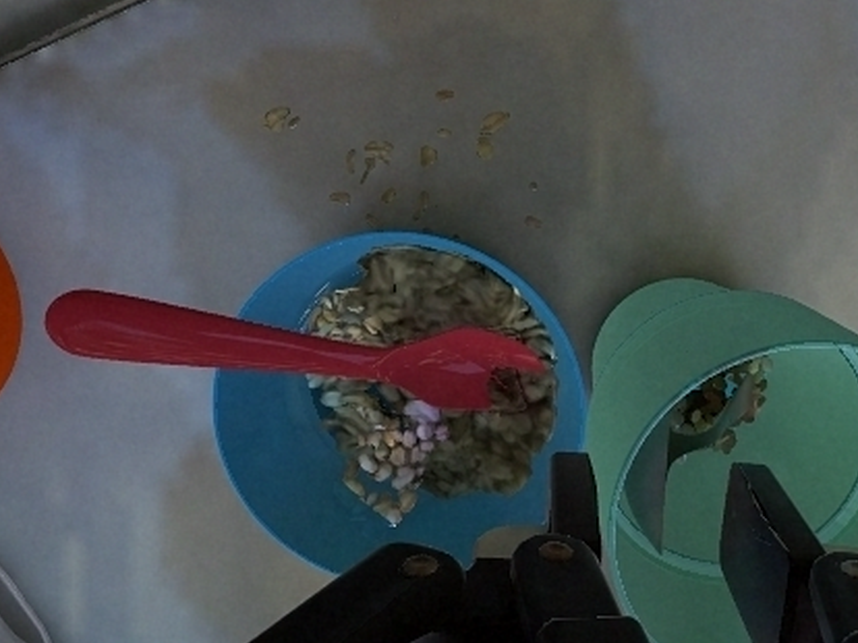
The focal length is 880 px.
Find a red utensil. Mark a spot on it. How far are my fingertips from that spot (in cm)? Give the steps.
Where the fingertips would meet: pixel (651, 504), depth ~ 16.8 cm
Red utensil: pixel (127, 334), depth ~ 25.6 cm
Forward = object depth - fingertip depth = 25.6 - 16.8 = 8.8 cm
Right of the fingertips ~ -14.0 cm
Down from the fingertips ~ -3.1 cm
Distance = sqrt(forward**2 + right**2 + down**2) = sqrt(8.8**2 + (-14.0)**2 + (-3.1)**2) = 16.8 cm
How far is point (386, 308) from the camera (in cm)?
31.0
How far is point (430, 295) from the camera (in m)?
0.31
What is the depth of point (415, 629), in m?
0.11
